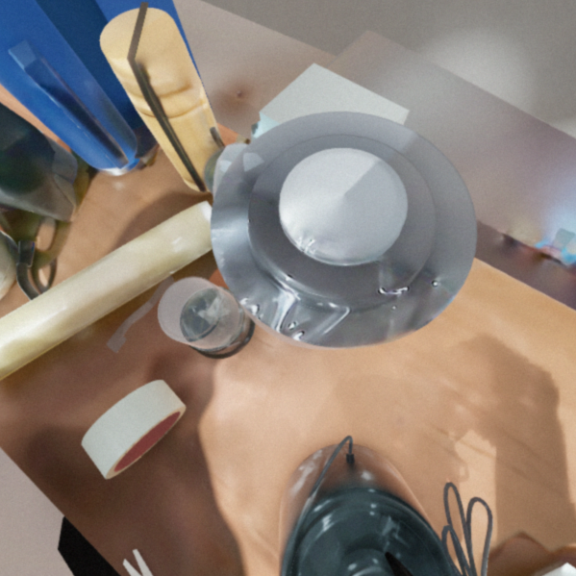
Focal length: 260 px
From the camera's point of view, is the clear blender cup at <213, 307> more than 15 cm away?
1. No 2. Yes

2

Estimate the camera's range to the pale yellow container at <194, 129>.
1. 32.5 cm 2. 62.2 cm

1

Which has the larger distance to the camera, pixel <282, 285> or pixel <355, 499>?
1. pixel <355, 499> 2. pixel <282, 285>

1

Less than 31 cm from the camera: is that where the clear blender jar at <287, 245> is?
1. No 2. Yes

2

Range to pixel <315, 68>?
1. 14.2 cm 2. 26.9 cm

2

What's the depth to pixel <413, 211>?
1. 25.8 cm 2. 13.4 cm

2

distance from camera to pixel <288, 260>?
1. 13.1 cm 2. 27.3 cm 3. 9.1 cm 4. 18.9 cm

1

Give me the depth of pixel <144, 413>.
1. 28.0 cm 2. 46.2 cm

1

